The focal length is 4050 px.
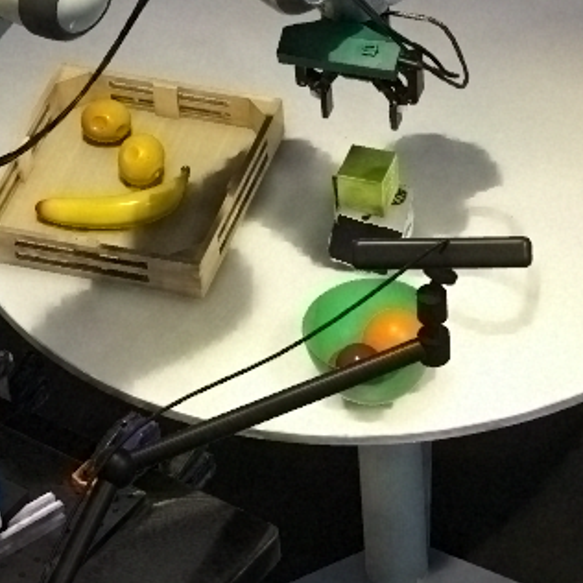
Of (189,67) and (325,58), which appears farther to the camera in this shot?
(189,67)

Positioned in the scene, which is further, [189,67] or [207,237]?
[189,67]

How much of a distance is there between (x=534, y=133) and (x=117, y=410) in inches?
39.11

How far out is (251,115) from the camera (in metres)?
4.769

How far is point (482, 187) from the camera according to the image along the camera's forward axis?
184.86 inches

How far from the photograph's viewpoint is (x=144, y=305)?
15.032ft

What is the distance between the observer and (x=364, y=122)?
4.794m

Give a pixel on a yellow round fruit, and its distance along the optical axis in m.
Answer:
[95,117], 4.755 m

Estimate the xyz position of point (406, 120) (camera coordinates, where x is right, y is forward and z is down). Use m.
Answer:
(0.136, 4.791, -0.202)

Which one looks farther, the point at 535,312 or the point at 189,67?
the point at 189,67

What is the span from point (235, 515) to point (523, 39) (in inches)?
34.74

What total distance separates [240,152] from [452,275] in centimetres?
87.2

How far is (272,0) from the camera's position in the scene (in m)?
4.233

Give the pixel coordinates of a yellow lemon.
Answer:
[146,166]

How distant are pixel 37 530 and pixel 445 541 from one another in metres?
1.159

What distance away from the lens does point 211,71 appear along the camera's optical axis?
4.882 m

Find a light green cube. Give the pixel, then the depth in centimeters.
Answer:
[358, 181], 451.6 centimeters

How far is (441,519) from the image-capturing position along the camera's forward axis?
5.340 metres

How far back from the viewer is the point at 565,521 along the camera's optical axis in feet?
17.465

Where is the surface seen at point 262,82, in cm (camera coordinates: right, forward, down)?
(-3.4, 486.1, -25.1)
